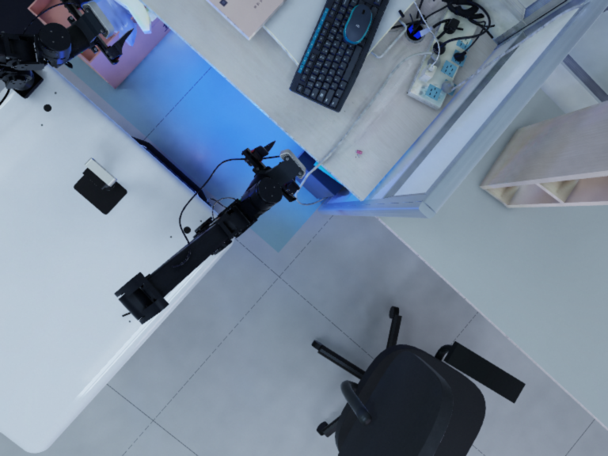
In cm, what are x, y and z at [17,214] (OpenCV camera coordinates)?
(-73.1, -3.5, 123.8)

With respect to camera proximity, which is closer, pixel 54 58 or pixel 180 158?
pixel 54 58

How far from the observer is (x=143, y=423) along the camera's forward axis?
2033 millimetres

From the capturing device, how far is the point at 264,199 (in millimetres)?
1025

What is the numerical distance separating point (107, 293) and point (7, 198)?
0.345 m

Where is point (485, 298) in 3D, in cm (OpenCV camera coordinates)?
(53.3, 20.8, 142.1)

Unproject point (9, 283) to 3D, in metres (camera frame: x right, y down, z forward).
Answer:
(-0.753, 0.141, 1.240)

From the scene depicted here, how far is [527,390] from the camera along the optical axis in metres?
2.265

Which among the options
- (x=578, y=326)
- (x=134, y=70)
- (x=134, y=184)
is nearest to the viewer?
(x=134, y=184)

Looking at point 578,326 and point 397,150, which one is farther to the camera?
point 578,326

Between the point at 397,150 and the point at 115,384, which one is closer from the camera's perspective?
the point at 397,150

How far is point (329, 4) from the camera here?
1249 mm

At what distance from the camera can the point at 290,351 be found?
6.915 ft

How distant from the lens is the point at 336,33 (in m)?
1.254

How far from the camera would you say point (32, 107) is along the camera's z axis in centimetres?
123.5

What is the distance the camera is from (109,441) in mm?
2016

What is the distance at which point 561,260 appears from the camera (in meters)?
1.450

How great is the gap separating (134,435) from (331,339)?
0.916 m

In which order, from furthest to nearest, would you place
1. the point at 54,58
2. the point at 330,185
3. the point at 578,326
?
the point at 330,185 > the point at 578,326 > the point at 54,58

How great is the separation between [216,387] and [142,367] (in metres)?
0.318

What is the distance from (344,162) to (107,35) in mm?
662

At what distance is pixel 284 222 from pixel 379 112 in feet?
2.755

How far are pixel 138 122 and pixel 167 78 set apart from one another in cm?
21.7
